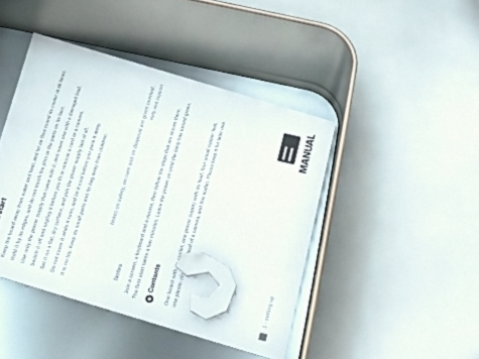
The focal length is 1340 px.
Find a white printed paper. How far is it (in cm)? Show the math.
Position in the image: (191, 161)
Edge pixels: (122, 313), (192, 79)
Span in pixels = sqrt((192 - 122)^2 + (313 - 79)^2) = 244 px
Physical span: about 10.7 cm
Depth = focal length * physical span / span in pixels = 1340 * 10.7 / 244 = 58.8 cm
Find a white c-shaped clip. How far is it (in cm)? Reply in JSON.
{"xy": [220, 297], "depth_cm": 53.7}
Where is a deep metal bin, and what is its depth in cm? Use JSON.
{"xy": [4, 358], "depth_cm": 52.5}
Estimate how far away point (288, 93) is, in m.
0.582
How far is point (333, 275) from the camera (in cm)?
55.3
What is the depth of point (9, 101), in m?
0.570
